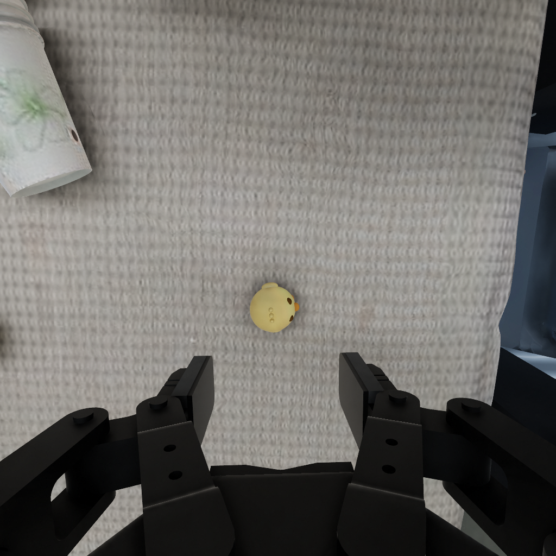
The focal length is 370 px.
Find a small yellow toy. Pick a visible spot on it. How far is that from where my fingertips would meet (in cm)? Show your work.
Where the fingertips would meet: at (276, 380), depth ≈ 14.8 cm
Small yellow toy: at (273, 302), depth ≈ 25.8 cm
Ahead = object depth - fingertip depth = 25.8 - 14.8 = 11.0 cm
Right of the fingertips ≈ -0.2 cm
Down from the fingertips ≈ -2.4 cm
Total distance = √(ahead² + right² + down²) = √(11.0² + (-0.2)² + (-2.4)²) = 11.3 cm
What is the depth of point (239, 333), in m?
0.295
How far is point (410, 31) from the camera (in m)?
0.259
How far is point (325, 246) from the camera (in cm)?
28.5
